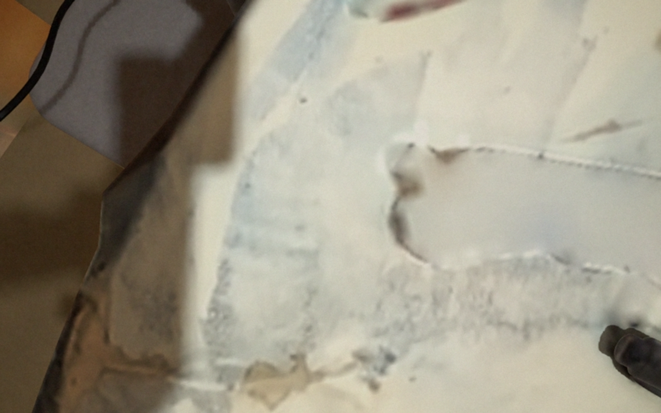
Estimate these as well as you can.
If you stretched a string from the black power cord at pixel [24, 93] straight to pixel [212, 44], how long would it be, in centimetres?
35.5 cm
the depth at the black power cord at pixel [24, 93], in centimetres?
40.0 cm
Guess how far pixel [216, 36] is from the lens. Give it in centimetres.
72.9 cm
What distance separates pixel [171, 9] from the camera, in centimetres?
73.3 cm
